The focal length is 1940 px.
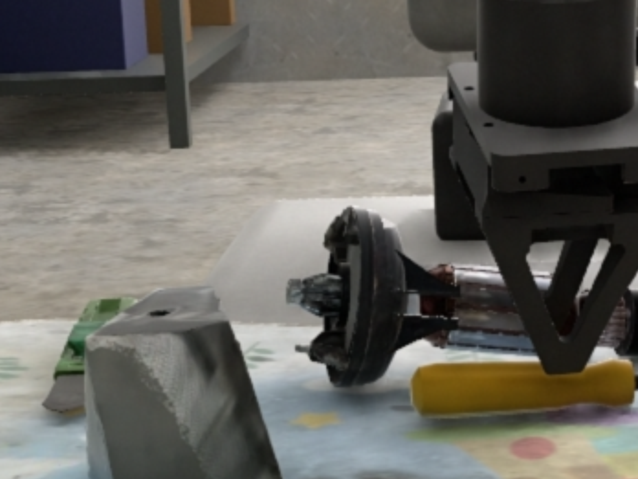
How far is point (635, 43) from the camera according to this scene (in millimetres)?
683

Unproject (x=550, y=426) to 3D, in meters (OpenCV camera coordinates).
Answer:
(0.087, 0.070, 0.724)

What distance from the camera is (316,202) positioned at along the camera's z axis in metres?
1.415

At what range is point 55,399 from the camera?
0.776 meters

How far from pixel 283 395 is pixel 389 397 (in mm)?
44

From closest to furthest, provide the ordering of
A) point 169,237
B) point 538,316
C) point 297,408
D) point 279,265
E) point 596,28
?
point 596,28 → point 538,316 → point 297,408 → point 279,265 → point 169,237

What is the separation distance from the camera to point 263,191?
2552 millimetres

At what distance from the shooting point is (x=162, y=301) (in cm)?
69.2

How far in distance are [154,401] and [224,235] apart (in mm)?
1642

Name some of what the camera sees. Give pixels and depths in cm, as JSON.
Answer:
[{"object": "grey faceted block", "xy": [171, 378], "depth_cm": 64.9}, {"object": "yellow screwdriver", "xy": [431, 397], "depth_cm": 72.8}]

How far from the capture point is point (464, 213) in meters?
1.258

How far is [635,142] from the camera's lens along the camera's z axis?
659mm

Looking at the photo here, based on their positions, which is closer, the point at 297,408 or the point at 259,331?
the point at 297,408

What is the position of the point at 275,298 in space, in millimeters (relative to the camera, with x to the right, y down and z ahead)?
(-25, 34, 1139)

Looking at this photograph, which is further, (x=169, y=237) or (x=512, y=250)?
(x=169, y=237)

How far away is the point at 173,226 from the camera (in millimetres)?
2357

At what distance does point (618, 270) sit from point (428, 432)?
0.316ft

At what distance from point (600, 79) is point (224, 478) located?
0.618ft
